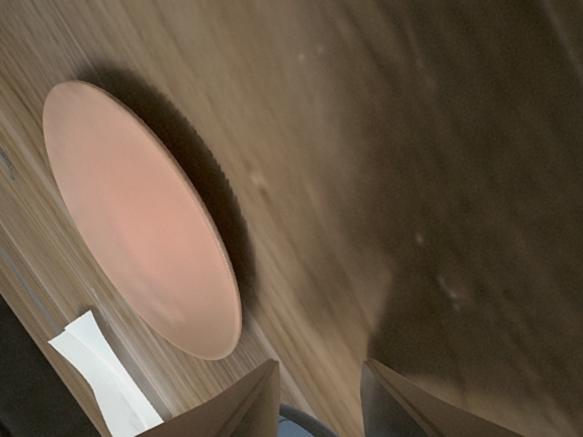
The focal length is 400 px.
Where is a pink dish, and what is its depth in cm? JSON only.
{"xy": [86, 150], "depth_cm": 14.0}
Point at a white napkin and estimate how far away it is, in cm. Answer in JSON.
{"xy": [137, 412], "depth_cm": 32.1}
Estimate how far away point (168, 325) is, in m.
0.159
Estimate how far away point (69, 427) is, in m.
0.600
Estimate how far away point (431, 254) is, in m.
0.075
